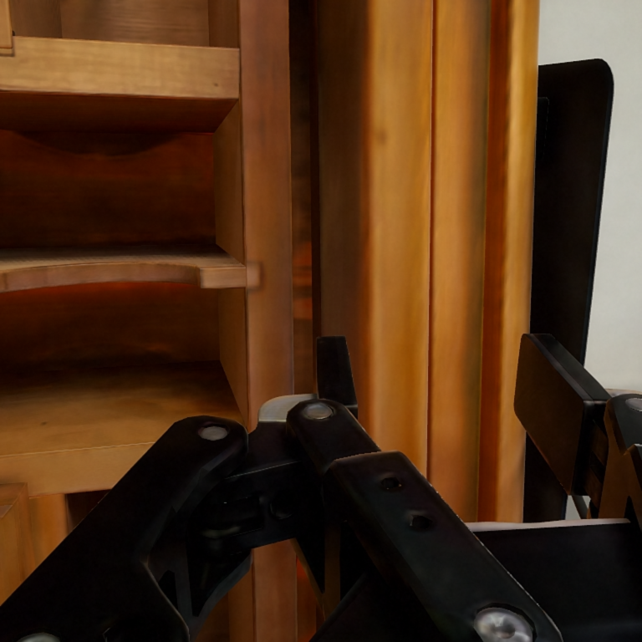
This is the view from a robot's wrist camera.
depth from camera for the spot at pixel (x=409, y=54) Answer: About 19.9 centimeters.
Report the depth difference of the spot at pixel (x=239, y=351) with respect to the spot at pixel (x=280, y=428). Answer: My estimate is 16.3 centimeters.
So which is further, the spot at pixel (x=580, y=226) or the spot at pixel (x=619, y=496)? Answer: The spot at pixel (x=580, y=226), by depth.
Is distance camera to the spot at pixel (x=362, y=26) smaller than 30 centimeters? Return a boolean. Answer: True
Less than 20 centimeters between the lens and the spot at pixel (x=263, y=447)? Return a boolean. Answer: True
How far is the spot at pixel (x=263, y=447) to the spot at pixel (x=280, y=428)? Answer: Around 0.7 centimeters, point to point.
